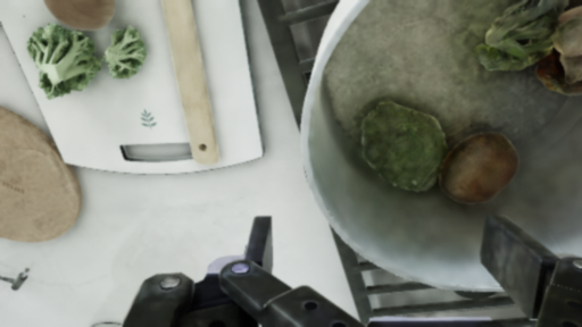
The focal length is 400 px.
(1) Give the depth of the brown mushroom at (482, 177) relative to the camera. In metres, please. No need to be exact.
Solution: 0.27
(2) Would you say the wooden spatula at (175, 26) lies more than 0.5 meters from where the camera is?
Solution: no
(3) Need depth of the surface at (235, 174) from the camera. In metres, please. No need to be exact.
Solution: 0.41
